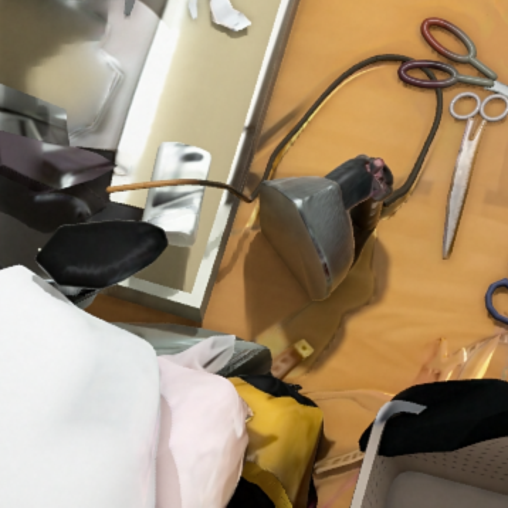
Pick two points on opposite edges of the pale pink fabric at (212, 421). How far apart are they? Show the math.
Actual size: about 8.5 cm
Endpoints: (160, 420), (245, 422)
Size in the image = sqrt((245 - 160)^2 + (422 - 420)^2) = 85 px
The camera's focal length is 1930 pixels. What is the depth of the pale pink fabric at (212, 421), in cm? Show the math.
Depth = focal length * actual size / size in the image = 1930 * 8.5 / 85 = 193.0 cm
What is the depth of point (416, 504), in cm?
200.3
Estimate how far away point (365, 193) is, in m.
1.922
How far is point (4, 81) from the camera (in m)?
2.090
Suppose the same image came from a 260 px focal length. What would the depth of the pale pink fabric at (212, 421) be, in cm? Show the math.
Depth = focal length * actual size / size in the image = 260 * 8.5 / 85 = 26.0 cm
